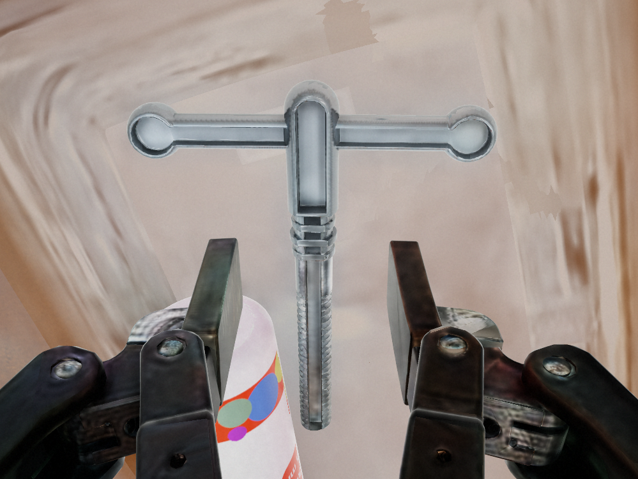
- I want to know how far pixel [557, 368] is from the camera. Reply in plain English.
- Roughly 11.0 centimetres.
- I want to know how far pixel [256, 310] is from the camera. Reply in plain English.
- Roughly 21.8 centimetres.
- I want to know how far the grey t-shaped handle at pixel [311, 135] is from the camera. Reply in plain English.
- Roughly 19.1 centimetres.
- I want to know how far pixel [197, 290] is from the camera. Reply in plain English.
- Roughly 13.3 centimetres.
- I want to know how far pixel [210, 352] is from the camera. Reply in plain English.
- Roughly 12.2 centimetres.
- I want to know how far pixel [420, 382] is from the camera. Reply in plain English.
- Roughly 10.7 centimetres.
